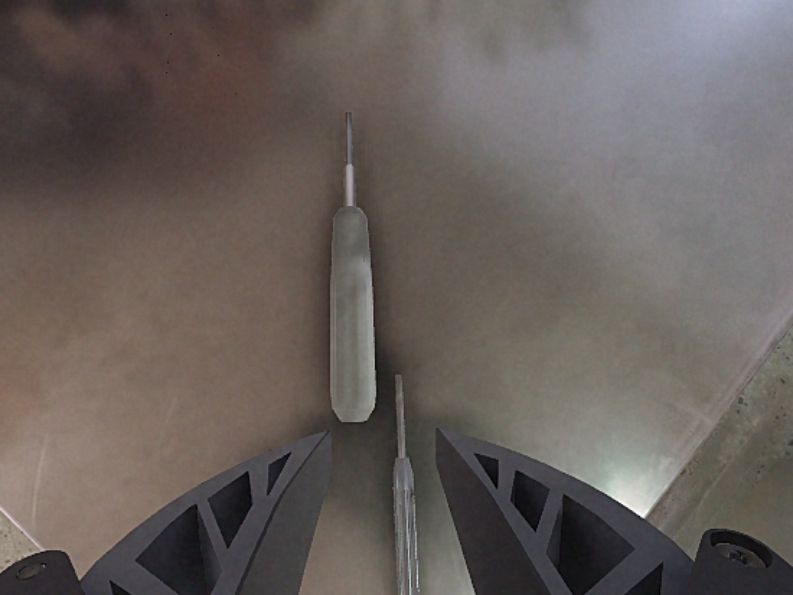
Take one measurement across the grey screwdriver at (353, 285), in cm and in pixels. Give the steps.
True size ≈ 7.9 cm
Edges: (353, 167), (353, 422)
Apparent size = 422 − 167 = 255 px
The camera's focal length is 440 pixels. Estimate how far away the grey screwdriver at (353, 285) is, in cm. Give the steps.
Distance from the camera = focal length × true size ÷ apparent size = 440 × 7.9 ÷ 255 = 13.6 cm
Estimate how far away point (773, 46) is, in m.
0.156
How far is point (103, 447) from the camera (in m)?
0.137
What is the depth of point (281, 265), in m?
0.145
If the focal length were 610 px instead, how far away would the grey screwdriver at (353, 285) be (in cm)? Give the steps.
Distance from the camera = focal length × true size ÷ apparent size = 610 × 7.9 ÷ 255 = 18.9 cm
